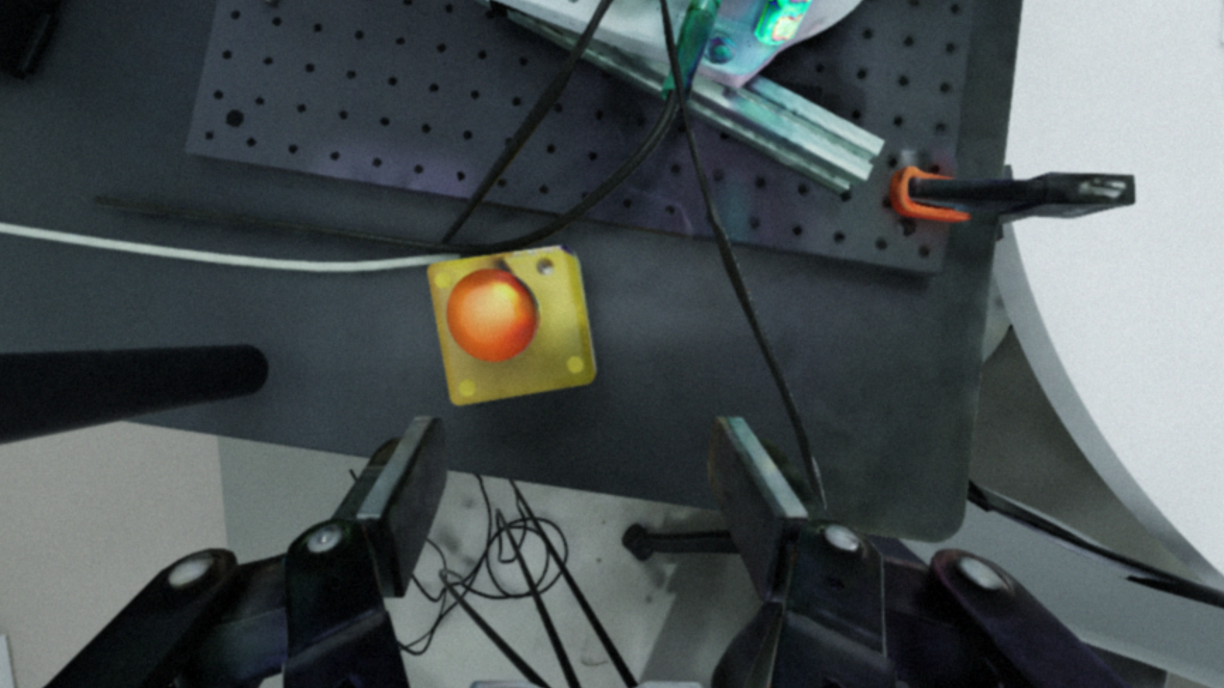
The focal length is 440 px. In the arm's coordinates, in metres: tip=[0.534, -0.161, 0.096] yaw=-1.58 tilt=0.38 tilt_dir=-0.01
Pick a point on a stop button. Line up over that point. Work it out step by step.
Stop button: at (526, 299)
Spot straight below the gripper: (574, 378)
Offset right in the image ≈ -0.020 m
Offset up in the image ≈ 0.042 m
Image right, in the arm's axes = (cos(yaw), sin(yaw)) = (cos(-1.58), sin(-1.58)) = (-0.009, -1.000)
Image up, in the arm's axes = (-sin(yaw), cos(yaw)) = (1.000, -0.009)
Move = offset right × image right + offset up × image up = -0.020 × (-0.009, -1.000) + 0.042 × (1.000, -0.009) = (0.042, 0.020) m
Target = tip + move = (0.534, -0.161) + (0.042, 0.020) = (0.576, -0.141) m
Distance to move = √(0.042² + 0.020²) = 0.047 m
Lined up to begin with (within 0.02 m)? 0.047 ≥ 0.02, so no
